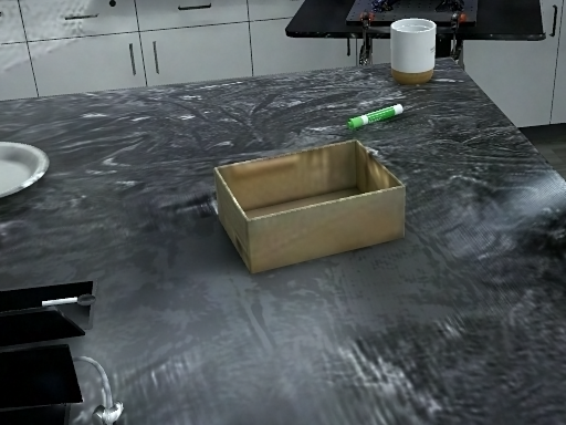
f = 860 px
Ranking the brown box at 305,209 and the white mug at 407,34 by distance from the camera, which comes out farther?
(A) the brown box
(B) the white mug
(B) the white mug
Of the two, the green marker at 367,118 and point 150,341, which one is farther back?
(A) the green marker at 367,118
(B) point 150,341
(A) the green marker at 367,118
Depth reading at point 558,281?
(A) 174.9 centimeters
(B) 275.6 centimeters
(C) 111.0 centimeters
(C) 111.0 centimeters
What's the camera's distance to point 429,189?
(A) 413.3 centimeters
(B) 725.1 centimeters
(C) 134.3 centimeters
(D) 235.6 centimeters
(C) 134.3 centimeters
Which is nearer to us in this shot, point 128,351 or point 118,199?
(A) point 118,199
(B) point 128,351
(B) point 128,351
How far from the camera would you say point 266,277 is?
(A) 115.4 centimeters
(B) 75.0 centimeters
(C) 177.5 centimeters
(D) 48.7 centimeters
(A) 115.4 centimeters
